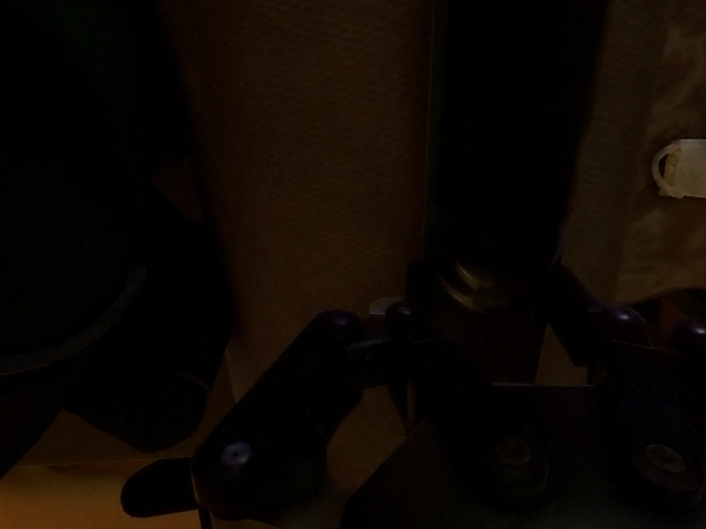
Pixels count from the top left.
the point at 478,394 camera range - 3 inches
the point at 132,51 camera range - 8 inches
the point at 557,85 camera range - 4 inches
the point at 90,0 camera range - 7 inches
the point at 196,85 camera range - 8 inches
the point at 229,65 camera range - 7 inches
